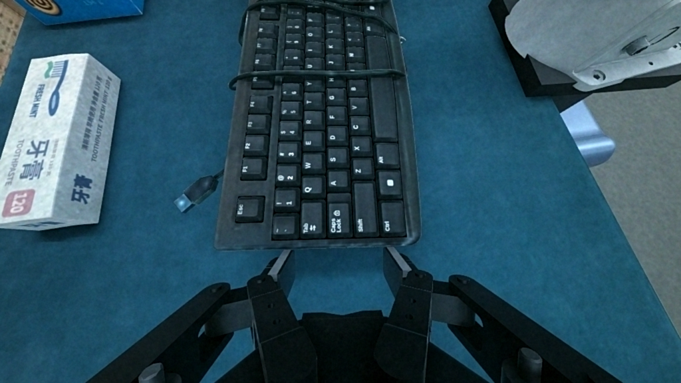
The side-to-side move that centers the gripper on the white toothpaste box @ (x=64, y=91) is 29.0 cm left.
The approach-axis offset between the TCP and the white toothpaste box @ (x=64, y=91) is 9.3 cm.
